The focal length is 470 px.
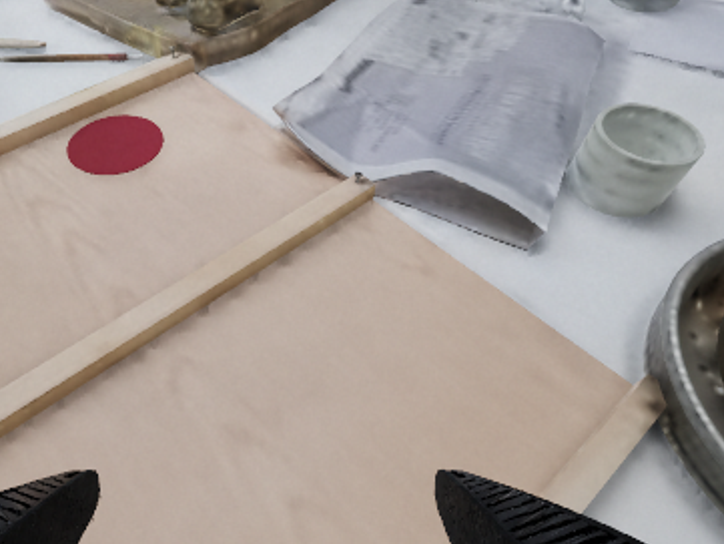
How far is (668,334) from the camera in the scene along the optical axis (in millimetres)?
332

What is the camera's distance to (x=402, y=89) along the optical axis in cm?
55.7

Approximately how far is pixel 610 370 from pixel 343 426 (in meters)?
0.193

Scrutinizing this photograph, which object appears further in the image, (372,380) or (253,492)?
(372,380)

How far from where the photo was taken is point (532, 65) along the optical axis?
1.845 ft

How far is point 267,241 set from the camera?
0.375m

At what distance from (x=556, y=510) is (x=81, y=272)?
1.212ft

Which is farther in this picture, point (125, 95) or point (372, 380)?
point (125, 95)

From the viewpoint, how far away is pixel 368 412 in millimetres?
305

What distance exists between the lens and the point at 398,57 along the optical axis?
0.596m

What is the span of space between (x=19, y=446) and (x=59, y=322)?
0.316 ft

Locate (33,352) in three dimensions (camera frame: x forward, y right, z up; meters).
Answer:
(0.300, -0.237, -0.059)

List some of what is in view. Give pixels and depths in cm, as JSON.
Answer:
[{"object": "grey printed papers", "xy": [480, 115], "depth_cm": 49.6}]

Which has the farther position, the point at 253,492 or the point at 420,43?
the point at 420,43

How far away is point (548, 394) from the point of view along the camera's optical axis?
1.090 feet

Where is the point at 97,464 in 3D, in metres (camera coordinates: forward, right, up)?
(0.255, -0.167, -0.121)

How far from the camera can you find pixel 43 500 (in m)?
0.089

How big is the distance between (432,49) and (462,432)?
466 millimetres
